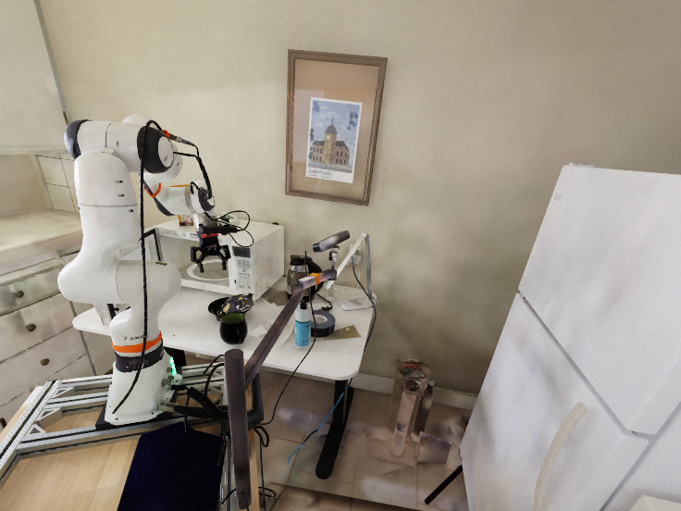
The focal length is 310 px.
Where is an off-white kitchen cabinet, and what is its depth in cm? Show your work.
Position in the image: (33, 329)
Edges: (10, 312), (27, 347)
Size in the image = √((27 - 10)² + (347 - 312)²) = 39 px
Physical size ≈ 18.8 cm
Depth = focal length × physical size / size in the image = 310 × 18.8 / 39 = 149.4 cm
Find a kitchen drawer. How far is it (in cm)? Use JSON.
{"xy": [49, 282], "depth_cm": 152.2}
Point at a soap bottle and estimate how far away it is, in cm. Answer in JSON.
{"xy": [300, 331], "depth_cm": 121.4}
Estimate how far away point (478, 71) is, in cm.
135.4
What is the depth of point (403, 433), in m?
1.64
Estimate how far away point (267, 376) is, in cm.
218.1
